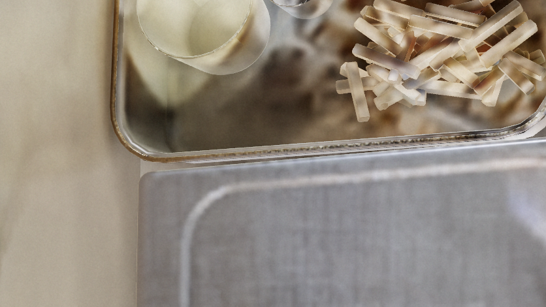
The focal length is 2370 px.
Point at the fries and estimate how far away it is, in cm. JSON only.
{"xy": [416, 59], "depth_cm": 152.3}
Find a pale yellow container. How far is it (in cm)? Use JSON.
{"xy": [182, 6], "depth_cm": 159.1}
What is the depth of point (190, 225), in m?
1.44
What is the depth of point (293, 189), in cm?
142.8
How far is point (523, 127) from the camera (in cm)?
145.3
